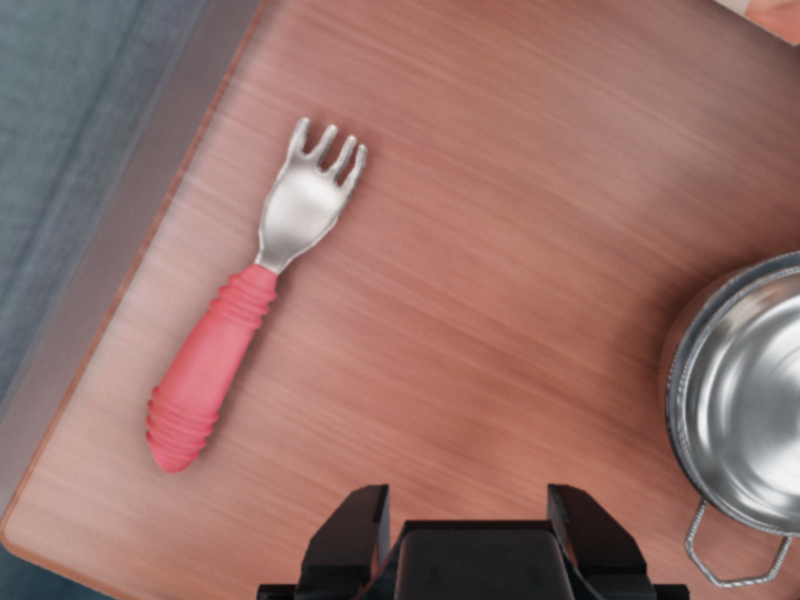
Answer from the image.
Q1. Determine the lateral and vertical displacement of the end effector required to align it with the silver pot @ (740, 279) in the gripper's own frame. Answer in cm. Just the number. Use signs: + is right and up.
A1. +8.8, +6.5

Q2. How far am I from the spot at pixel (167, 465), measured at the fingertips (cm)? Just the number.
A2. 11.7

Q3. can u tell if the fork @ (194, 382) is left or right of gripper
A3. left

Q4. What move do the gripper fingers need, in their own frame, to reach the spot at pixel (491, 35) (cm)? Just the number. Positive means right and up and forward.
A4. +0.9, +14.6, +7.0

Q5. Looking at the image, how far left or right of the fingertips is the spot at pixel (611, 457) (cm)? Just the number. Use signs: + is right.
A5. +5.7

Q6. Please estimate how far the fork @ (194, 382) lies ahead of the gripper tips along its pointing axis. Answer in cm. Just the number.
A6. 4.4

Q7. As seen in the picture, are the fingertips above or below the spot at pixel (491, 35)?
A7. below

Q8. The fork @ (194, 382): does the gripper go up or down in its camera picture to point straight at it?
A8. up

